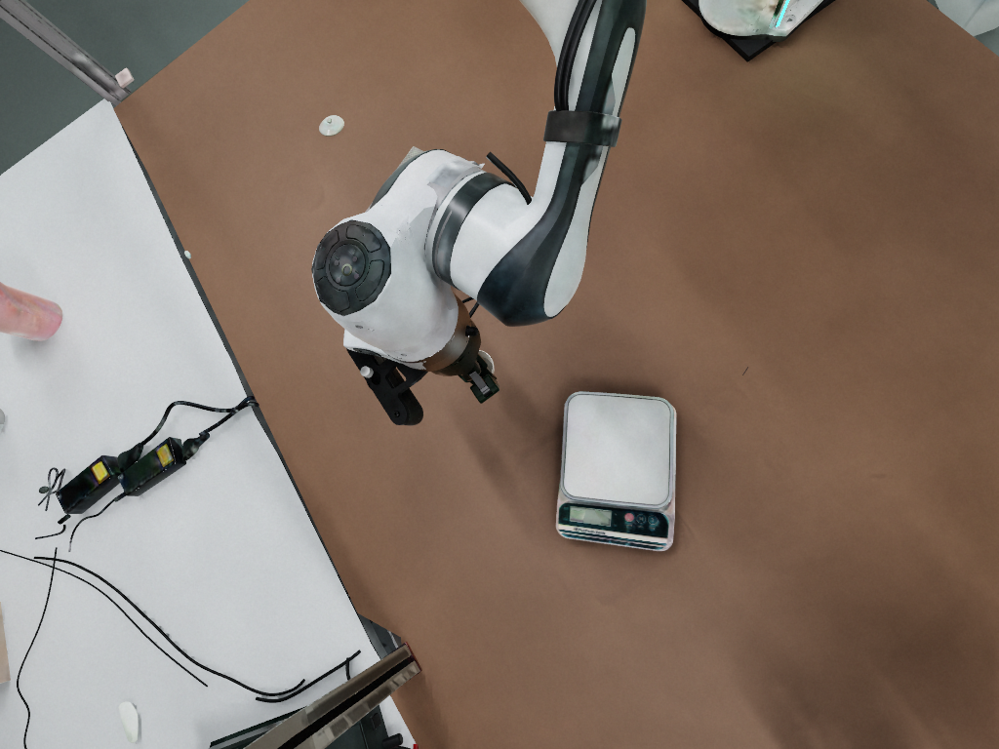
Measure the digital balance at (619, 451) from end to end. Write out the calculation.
True size: about 19.8 cm
Endpoints: (613, 545), (624, 394)
Size in pixels = sqrt((624 - 613)^2 + (545 - 394)^2) = 151 px
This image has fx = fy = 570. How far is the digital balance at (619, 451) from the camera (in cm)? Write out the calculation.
Depth = focal length * true size / size in pixels = 570 * 19.8 / 151 = 74.7 cm
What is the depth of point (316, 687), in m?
0.802
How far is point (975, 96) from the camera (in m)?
0.793
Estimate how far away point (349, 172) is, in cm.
98.6
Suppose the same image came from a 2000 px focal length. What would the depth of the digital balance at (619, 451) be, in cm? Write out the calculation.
Depth = focal length * true size / size in pixels = 2000 * 19.8 / 151 = 262.3 cm
